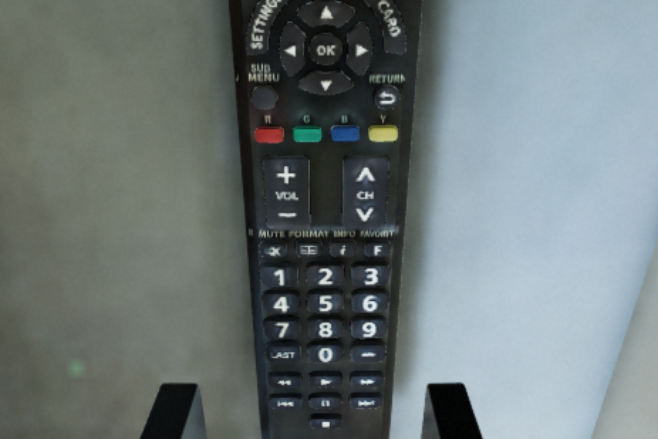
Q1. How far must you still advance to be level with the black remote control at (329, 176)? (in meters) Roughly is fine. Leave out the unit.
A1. 0.07

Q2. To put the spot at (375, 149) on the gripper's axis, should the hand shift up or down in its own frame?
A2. up

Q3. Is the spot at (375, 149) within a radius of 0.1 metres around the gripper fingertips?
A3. Yes

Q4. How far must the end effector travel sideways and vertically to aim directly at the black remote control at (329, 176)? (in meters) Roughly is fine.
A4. 0.00 to the right, 0.02 up

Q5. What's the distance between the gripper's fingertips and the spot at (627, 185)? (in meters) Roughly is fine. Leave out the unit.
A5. 0.14

